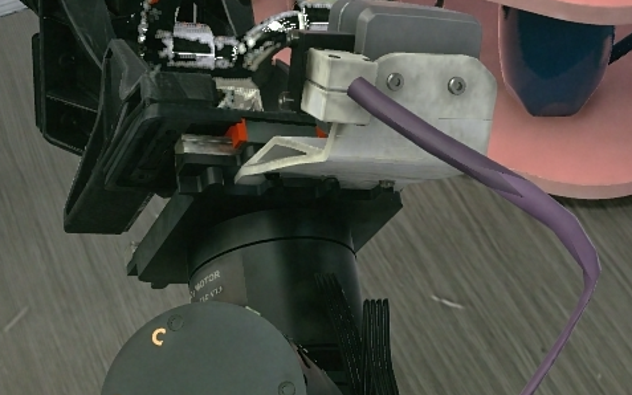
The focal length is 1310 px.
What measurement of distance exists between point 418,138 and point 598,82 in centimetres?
62.9

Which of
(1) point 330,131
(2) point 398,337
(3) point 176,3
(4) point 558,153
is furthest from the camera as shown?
(4) point 558,153

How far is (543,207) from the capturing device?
32.8 cm

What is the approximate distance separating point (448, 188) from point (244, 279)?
560 millimetres

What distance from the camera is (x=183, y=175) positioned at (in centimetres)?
40.6

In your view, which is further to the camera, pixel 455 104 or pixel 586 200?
pixel 586 200

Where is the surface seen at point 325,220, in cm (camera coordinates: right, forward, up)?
(0.3, 42.9, -0.8)

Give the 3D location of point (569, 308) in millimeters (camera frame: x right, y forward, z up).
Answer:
(171, 884, -75)

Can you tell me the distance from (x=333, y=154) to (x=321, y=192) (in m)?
0.05

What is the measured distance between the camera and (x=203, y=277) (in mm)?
426

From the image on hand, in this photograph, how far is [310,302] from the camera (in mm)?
411

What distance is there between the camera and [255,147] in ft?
1.32

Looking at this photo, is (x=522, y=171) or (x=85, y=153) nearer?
(x=85, y=153)

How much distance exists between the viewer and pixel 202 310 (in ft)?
1.13

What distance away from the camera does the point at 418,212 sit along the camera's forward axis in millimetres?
947

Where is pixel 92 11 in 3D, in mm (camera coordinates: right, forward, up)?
(-97, 568, 81)

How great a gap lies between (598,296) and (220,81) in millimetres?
457

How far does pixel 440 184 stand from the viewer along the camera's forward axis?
0.96 metres

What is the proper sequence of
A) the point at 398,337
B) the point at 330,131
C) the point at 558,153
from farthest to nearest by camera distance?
the point at 558,153 → the point at 398,337 → the point at 330,131

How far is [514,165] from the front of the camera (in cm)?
93.2

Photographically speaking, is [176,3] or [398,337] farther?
[398,337]

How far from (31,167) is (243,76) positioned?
52.5 cm

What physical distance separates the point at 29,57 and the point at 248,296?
28.30 inches
